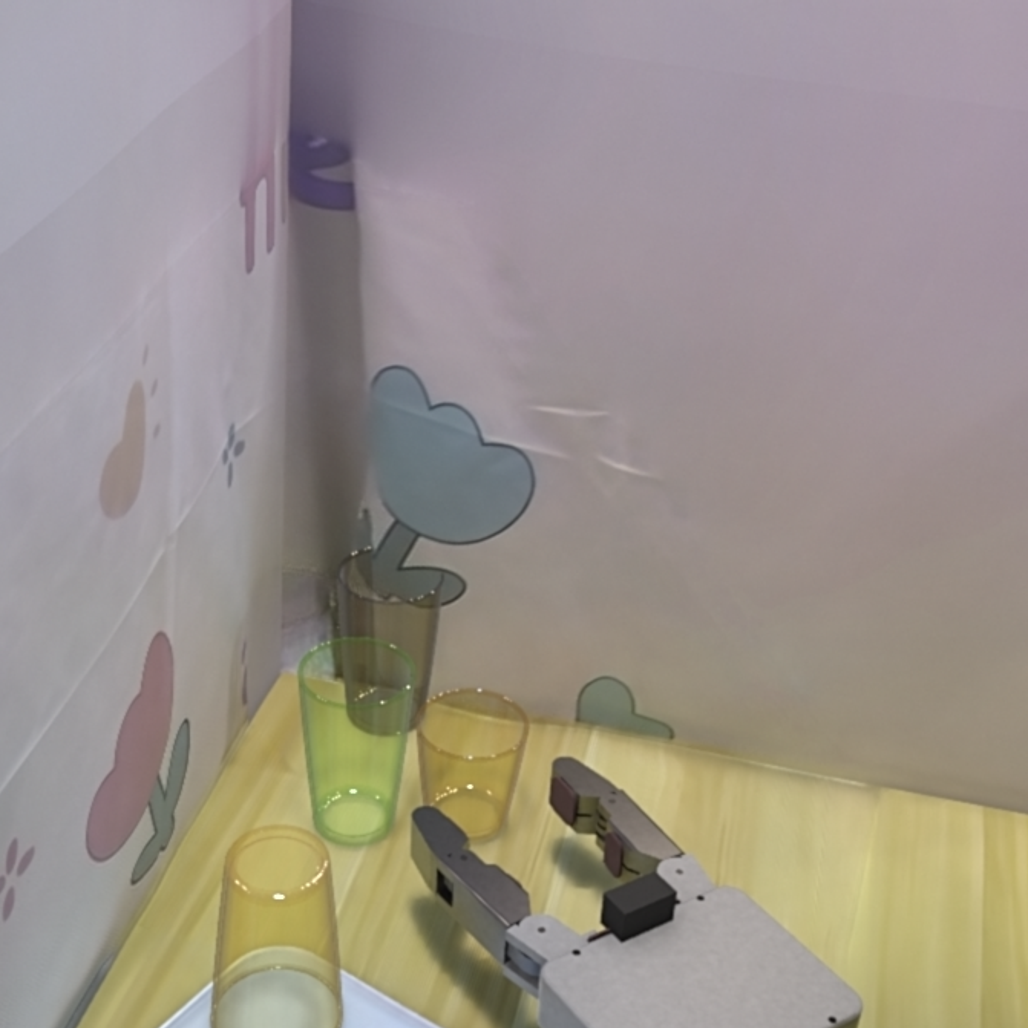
estimated depth of the amber cup at (486, 737) (centimetres) ... 114.2
the green cup at (368, 719) maximum length (centimetres) ... 15.3
the green cup at (368, 719) est. width (centimetres) ... 7.1
